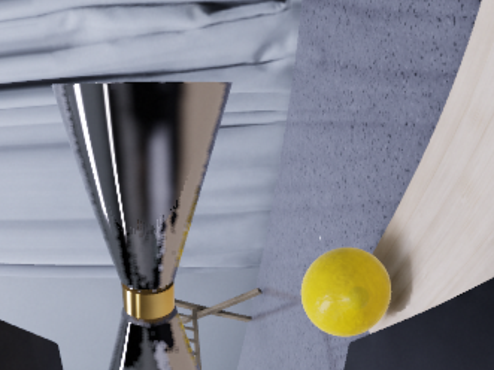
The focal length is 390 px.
### If I want the fingers aimed exactly at pixel (x=384, y=105), how do I shift them without going forward in cm?
right: 14.9 cm, then up: 6.3 cm

### distance gripper fingertips→the yellow lemon in cm?
~16.5 cm

### gripper pushed 5 cm where it points... still short of pixel (x=446, y=281)? (yes/no)
yes

